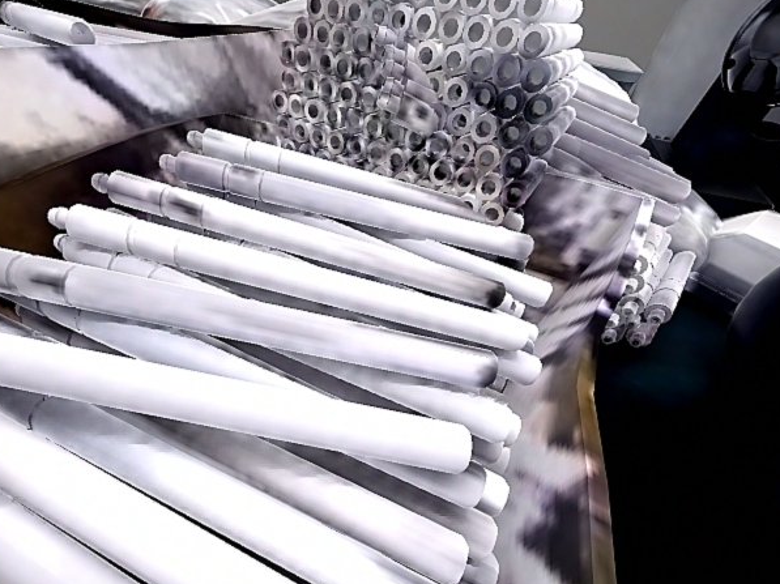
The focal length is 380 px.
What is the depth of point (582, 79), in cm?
20.2
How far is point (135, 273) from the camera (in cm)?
11.7
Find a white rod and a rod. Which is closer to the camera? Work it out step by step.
White rod: at (438, 363), depth ≈ 9.2 cm
Rod: at (64, 29), depth ≈ 14.5 cm
Comparison: 9.2 < 14.5
Answer: white rod
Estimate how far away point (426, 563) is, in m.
0.074
